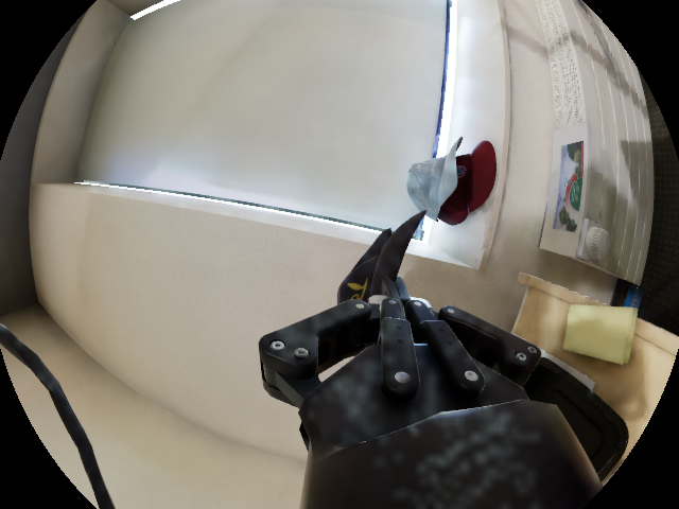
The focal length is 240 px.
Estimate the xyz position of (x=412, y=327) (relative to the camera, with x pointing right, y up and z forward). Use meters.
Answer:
(0.038, -0.038, 0.119)

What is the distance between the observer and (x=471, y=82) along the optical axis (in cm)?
54.7

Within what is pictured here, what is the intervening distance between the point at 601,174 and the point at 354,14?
41.46 inches

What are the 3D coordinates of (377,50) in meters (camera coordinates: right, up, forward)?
(0.146, 0.793, 0.700)

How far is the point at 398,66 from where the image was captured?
709 millimetres

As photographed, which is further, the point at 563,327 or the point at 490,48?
the point at 490,48

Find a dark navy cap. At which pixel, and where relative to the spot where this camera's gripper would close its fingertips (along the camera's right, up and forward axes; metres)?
[389, 265], offset (-0.001, 0.016, -0.004)

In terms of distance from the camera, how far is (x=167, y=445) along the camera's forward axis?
19.45 inches

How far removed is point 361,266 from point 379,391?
8.26 inches

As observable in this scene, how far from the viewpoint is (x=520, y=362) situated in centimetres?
7.3

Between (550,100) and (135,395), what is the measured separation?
172.2 cm

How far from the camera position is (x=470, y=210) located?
20.00 inches

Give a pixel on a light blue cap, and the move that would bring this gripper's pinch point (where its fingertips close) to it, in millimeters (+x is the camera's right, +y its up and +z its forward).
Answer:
(422, 182), offset (174, 204, 400)

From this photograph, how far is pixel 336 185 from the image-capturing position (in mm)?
811

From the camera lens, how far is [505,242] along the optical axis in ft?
1.475

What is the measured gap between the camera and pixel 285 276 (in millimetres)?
495

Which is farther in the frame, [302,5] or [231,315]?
[302,5]

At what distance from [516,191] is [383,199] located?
455 millimetres

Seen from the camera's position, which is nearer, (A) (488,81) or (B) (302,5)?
(A) (488,81)
